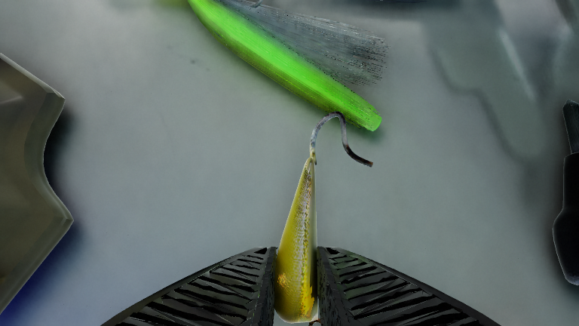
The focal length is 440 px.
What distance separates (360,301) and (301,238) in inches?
1.16

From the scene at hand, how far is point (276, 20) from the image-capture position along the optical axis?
175 millimetres

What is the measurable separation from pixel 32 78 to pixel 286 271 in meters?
0.119

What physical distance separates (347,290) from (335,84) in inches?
3.81

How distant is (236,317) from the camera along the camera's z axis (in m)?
0.075

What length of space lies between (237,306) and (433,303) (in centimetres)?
3.5

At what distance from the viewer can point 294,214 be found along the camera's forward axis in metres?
0.112

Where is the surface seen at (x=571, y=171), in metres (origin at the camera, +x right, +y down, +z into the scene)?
(0.100, 0.003, 0.158)

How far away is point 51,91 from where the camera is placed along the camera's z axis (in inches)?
6.20

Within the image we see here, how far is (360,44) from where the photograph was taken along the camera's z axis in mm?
175

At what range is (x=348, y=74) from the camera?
0.172 metres

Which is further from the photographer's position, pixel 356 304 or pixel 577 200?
pixel 577 200

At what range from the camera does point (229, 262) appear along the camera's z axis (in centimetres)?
9.9

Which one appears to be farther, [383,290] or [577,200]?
[577,200]

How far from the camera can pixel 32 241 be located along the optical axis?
0.466ft

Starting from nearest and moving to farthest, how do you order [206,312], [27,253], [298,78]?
[206,312] < [27,253] < [298,78]

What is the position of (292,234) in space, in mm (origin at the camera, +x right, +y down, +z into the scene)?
(1, 18, 109)
